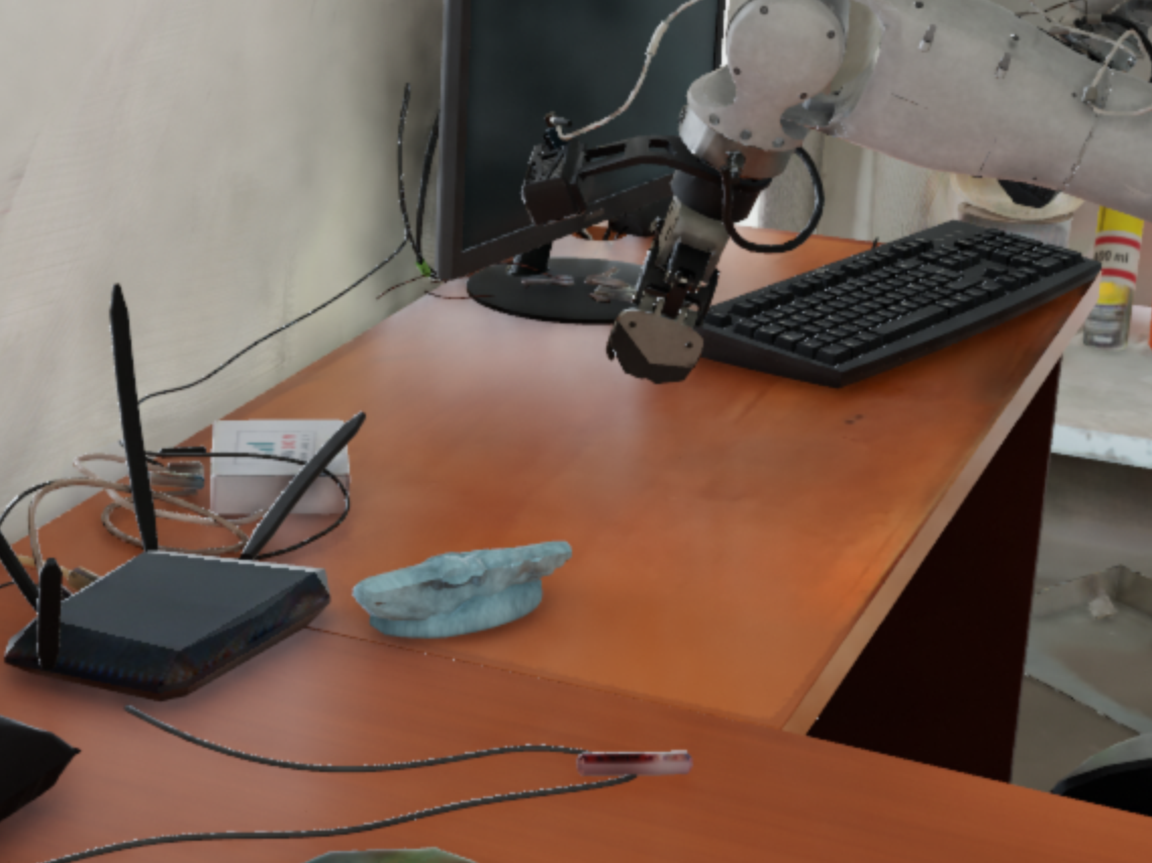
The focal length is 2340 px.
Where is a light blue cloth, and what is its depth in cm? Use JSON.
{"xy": [496, 577], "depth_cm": 138.6}
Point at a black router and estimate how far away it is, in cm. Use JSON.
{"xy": [124, 629], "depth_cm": 132.0}
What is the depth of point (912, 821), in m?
1.170
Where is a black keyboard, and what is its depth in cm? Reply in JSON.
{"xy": [859, 320], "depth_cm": 190.9}
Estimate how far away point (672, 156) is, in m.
1.529
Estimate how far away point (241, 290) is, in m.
1.774
